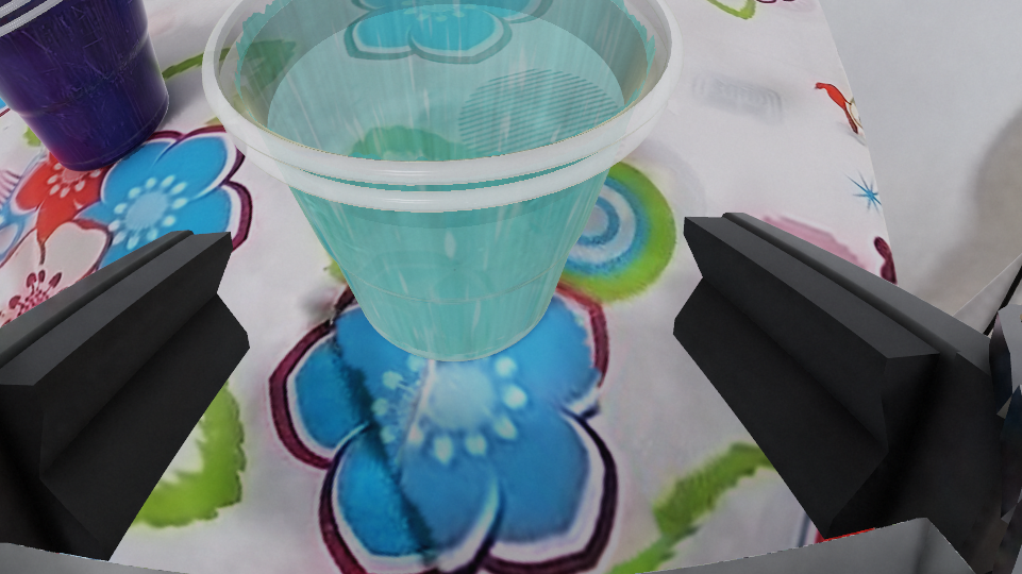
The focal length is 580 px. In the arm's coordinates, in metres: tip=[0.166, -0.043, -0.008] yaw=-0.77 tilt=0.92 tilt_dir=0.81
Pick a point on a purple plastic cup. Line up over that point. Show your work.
Purple plastic cup: at (47, 38)
Spot straight below the gripper: (463, 350)
Gap right in the image ≈ -0.118 m
Gap up in the image ≈ 0.073 m
Image right, in the arm's axes = (cos(yaw), sin(yaw)) = (cos(-0.77), sin(-0.77)) = (0.718, -0.696)
Image up, in the arm's axes = (-sin(yaw), cos(yaw)) = (0.696, 0.718)
Move = gap right * image right + gap up * image up = -0.118 * (0.718, -0.696) + 0.073 * (0.696, 0.718) = (-0.034, 0.135) m
Goal = tip + move = (0.166, -0.043) + (-0.034, 0.135) = (0.132, 0.092) m
Distance to move = sqrt((-0.034)^2 + 0.135^2) = 0.139 m
Lined up before moving (within 0.02 m)? 0.139 >= 0.02, so no
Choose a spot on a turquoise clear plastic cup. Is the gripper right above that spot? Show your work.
Turquoise clear plastic cup: at (454, 81)
Spot straight below the gripper: (463, 350)
Gap right in the image ≈ 0.000 m
Gap up in the image ≈ 0.053 m
Image right, in the arm's axes = (cos(yaw), sin(yaw)) = (cos(-0.77), sin(-0.77)) = (0.718, -0.696)
Image up, in the arm's axes = (-sin(yaw), cos(yaw)) = (0.696, 0.718)
Move = gap right * image right + gap up * image up = 0.000 * (0.718, -0.696) + 0.053 * (0.696, 0.718) = (0.037, 0.038) m
Goal = tip + move = (0.166, -0.043) + (0.037, 0.038) = (0.203, -0.005) m
Distance to move = sqrt(0.037^2 + 0.038^2) = 0.053 m
Lined up (within 0.02 m)? 0.053 >= 0.02, so no
